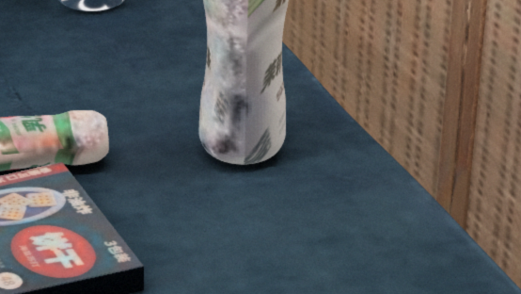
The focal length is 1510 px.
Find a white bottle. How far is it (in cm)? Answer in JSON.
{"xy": [241, 87], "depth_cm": 108.3}
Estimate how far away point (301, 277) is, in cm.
98.4
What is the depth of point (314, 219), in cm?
105.0
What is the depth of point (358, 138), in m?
1.161
